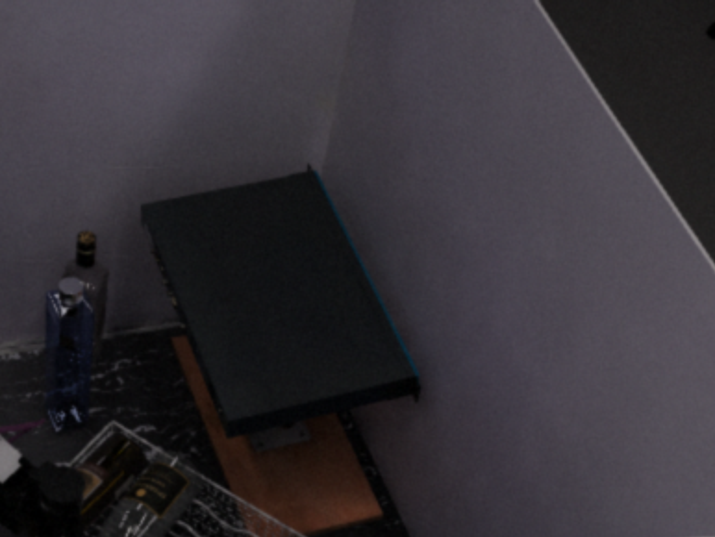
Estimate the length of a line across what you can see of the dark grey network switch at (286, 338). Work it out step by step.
Actual size: about 56.9 cm
Opposite edges: (226, 188), (360, 523)
Apparent size = sqrt((360 - 226)^2 + (523 - 188)^2) = 361 px
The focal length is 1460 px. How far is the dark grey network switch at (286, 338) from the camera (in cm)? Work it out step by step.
Depth = focal length * actual size / apparent size = 1460 * 56.9 / 361 = 230.1 cm
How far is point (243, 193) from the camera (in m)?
2.292
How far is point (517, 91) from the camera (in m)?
1.737
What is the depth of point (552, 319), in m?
1.755
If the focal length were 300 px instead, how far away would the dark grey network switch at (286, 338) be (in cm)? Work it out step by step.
Depth = focal length * actual size / apparent size = 300 * 56.9 / 361 = 47.3 cm
